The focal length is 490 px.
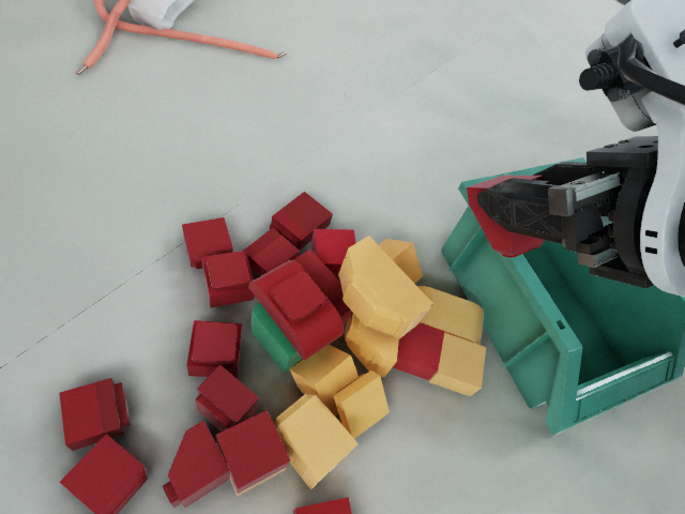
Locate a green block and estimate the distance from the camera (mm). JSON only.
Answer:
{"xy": [264, 323], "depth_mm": 321}

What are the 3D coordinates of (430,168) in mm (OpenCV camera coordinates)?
(85, -85, 473)

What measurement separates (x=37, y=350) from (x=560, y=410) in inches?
13.21

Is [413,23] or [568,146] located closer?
[568,146]

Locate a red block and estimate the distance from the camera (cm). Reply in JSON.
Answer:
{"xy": [197, 457], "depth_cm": 27.1}

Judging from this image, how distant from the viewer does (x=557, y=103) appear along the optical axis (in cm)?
57.0

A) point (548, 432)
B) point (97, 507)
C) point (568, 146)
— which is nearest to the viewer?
point (97, 507)

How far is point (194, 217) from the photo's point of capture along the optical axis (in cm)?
39.2

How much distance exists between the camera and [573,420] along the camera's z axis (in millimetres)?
321

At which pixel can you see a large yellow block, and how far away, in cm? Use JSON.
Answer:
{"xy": [366, 296], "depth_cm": 31.2}

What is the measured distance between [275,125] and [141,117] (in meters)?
0.12

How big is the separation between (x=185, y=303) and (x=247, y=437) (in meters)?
0.12

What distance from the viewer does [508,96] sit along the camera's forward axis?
22.00 inches

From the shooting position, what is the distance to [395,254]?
374mm

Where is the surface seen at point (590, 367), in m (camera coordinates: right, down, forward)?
(0.194, 0.087, 0.386)

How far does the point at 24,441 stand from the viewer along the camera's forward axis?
0.29 meters

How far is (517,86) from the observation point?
1.881 feet

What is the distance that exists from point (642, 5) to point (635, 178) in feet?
0.21

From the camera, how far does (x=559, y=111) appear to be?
0.56m

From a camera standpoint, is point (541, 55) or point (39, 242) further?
point (541, 55)
